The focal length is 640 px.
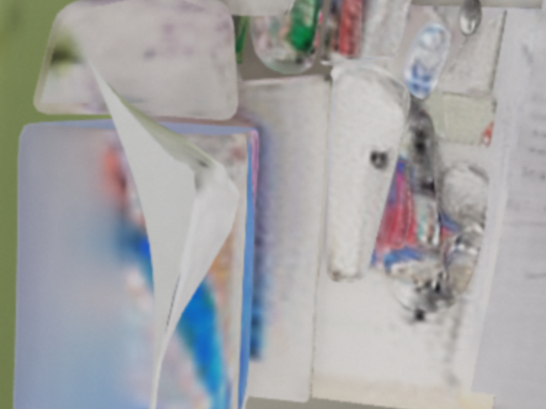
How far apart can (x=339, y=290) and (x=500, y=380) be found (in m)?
0.10

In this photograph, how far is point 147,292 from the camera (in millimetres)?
260

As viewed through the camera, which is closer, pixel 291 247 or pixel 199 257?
pixel 199 257

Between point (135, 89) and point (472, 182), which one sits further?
point (472, 182)

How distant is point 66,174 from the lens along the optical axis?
0.845 feet

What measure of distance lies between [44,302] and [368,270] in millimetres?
173

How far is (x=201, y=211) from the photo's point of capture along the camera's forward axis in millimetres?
184

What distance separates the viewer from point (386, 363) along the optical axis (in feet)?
1.23

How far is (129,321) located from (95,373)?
0.089ft

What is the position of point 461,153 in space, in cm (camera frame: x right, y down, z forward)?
(10.3, -2.8, 35.2)

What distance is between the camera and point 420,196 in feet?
1.15

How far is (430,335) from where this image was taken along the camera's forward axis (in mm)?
370

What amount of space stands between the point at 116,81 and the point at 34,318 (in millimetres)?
105

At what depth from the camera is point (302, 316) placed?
35.7cm

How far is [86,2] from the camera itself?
252 mm

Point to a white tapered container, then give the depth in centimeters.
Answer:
(375, 121), 34.1 centimeters

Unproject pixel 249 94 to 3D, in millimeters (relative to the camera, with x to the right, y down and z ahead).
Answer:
(-13, -59, 341)

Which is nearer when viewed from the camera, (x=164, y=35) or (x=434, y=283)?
(x=164, y=35)
